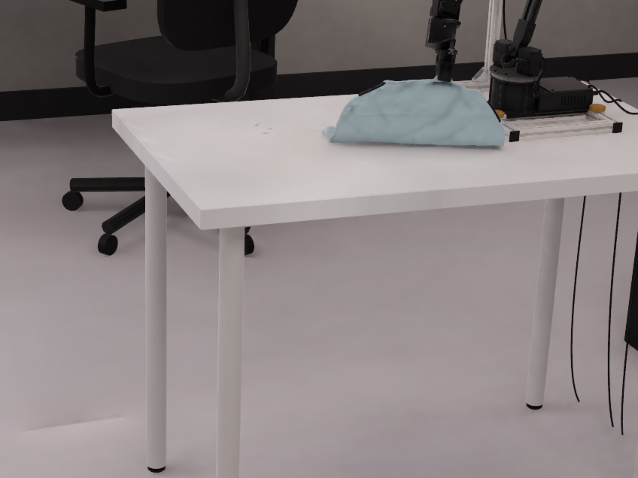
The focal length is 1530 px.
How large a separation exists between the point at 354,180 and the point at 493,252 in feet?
5.87

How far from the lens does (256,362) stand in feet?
11.60

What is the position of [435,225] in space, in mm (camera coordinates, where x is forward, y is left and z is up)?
(4435, -340, 41)

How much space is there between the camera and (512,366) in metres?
3.56

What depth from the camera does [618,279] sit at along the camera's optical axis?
409.2cm

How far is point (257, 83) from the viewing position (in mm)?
4125

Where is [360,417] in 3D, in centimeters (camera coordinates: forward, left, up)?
(329.8, -8.9, -38.6)

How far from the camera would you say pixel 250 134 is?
272.7cm

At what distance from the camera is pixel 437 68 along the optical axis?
266.3cm

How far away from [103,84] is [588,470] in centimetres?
171.8

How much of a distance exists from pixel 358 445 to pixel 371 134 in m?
0.79

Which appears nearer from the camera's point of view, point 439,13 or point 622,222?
point 439,13

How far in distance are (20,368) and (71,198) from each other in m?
1.03

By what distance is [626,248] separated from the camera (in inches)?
169.97

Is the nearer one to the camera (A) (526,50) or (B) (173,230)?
(A) (526,50)

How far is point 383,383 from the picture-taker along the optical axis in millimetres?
3455

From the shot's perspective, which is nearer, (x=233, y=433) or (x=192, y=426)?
(x=233, y=433)
